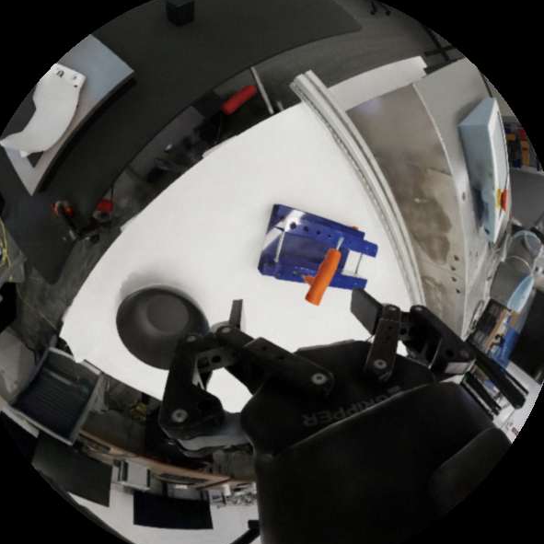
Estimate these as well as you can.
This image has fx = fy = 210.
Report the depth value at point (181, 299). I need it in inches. Roughly 13.8 inches from the viewpoint.
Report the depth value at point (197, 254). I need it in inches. Roughly 13.3 inches from the viewpoint.
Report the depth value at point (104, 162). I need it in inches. Roughly 9.5 inches from the viewpoint.
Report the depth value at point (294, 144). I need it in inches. Roughly 12.5 inches from the viewpoint.
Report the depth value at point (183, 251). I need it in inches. Roughly 12.9 inches from the viewpoint.
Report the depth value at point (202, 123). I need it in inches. Roughly 29.2 inches from the viewpoint.
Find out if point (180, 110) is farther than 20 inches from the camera Nope.
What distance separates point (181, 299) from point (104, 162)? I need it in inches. roughly 11.8 inches
